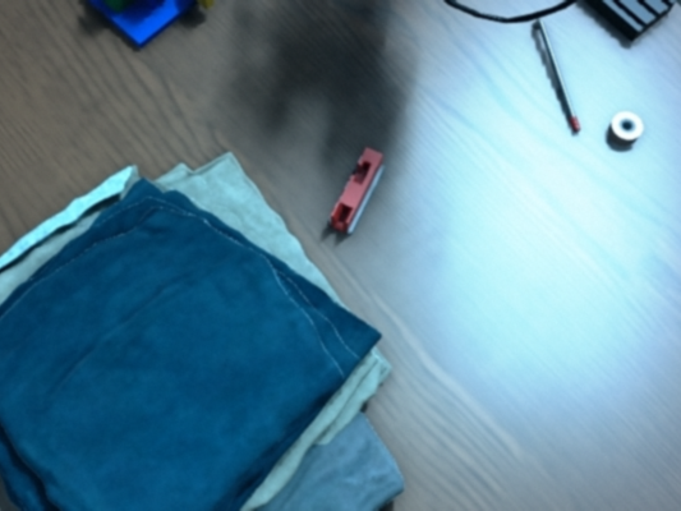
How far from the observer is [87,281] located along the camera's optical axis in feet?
2.594

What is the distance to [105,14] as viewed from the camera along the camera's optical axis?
980 mm

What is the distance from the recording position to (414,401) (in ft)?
2.800

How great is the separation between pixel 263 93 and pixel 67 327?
32.5cm

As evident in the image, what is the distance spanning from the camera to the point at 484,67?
3.241ft

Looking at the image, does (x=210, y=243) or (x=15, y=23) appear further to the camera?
(x=15, y=23)

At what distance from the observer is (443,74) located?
0.982 meters

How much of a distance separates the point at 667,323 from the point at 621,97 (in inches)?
9.40

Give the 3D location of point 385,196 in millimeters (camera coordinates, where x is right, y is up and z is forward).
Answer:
(43, 57, 928)

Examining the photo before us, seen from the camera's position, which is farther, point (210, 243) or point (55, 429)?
point (210, 243)

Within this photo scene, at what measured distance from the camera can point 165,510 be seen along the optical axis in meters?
0.705

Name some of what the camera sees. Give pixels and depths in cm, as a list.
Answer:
- grey ring (619,130): 95.0 cm
- red slotted block (367,174): 90.6 cm
- thin rod (539,26): 99.3 cm
- dark blue folded clothes (162,331): 76.0 cm

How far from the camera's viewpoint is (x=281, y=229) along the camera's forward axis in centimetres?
90.3

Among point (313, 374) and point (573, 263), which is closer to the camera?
point (313, 374)

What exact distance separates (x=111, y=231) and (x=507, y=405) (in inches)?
14.79

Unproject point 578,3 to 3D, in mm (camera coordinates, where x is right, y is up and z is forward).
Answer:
(249, 264, 1023)

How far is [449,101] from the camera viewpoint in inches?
38.21

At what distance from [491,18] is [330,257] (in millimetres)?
264
